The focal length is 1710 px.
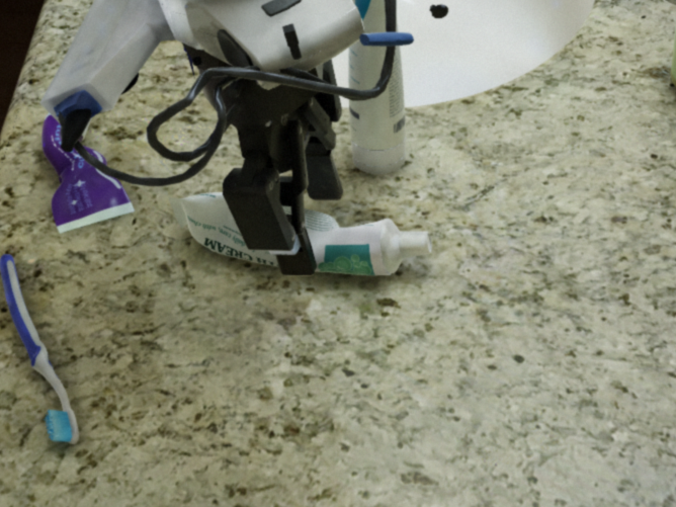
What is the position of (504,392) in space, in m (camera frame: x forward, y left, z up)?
(0.975, -0.095, -0.079)

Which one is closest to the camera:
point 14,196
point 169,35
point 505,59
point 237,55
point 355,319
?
point 237,55

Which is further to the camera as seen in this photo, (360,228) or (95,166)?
(360,228)

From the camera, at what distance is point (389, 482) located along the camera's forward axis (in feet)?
3.03

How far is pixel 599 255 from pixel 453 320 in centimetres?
11.1

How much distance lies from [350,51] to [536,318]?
8.51 inches

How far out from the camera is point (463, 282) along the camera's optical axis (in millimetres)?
1054

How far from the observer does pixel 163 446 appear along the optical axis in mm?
950

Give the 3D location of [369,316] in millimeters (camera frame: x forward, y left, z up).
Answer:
(1032, -19, -38)

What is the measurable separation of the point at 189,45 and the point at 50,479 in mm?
249

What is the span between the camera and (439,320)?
3.369 feet

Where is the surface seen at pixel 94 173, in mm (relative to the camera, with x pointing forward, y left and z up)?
(1136, 162, 53)

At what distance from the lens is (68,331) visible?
103.2 cm

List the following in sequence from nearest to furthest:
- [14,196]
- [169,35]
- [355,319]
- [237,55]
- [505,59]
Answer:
[237,55] < [169,35] < [355,319] < [14,196] < [505,59]

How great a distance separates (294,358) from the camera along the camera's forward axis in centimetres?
100.4

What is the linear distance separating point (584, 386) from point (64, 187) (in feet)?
1.24

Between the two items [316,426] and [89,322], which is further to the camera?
[89,322]

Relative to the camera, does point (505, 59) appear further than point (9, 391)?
Yes

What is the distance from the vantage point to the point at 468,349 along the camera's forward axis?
3.297 ft

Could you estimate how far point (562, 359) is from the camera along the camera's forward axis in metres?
0.99

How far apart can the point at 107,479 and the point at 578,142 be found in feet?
1.39

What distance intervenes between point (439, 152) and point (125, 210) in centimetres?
21.8

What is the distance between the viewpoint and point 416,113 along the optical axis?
1205 millimetres
